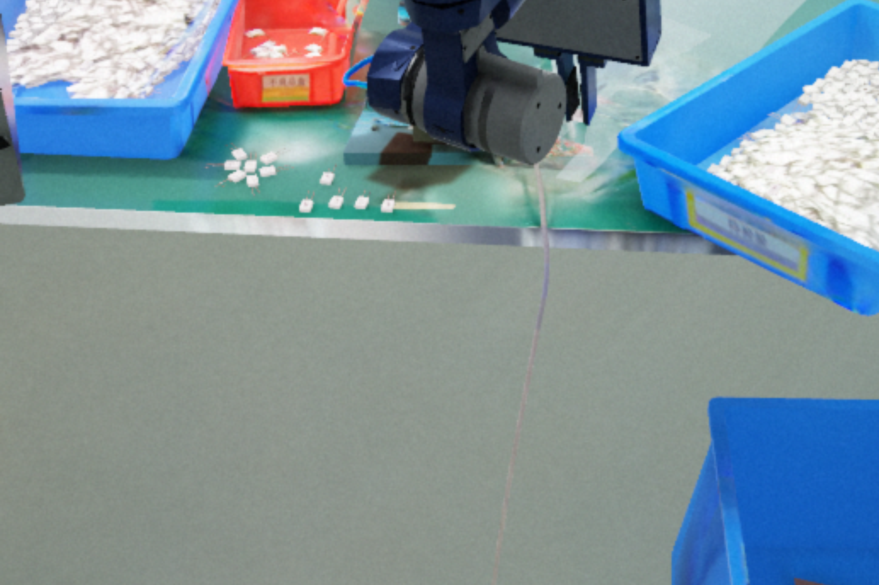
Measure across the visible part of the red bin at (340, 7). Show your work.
Physical size ≈ 14.4 cm
Opposite edges: (226, 46), (356, 46)
Apparent size = 356 - 226 = 130 px
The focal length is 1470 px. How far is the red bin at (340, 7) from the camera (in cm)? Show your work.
Depth = focal length × physical size / apparent size = 1470 × 14.4 / 130 = 162.8 cm
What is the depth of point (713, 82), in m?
1.497
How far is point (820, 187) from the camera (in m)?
1.428
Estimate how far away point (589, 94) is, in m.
1.368
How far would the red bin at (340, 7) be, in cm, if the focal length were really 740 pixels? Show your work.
Depth = focal length × physical size / apparent size = 740 × 14.4 / 130 = 82.0 cm
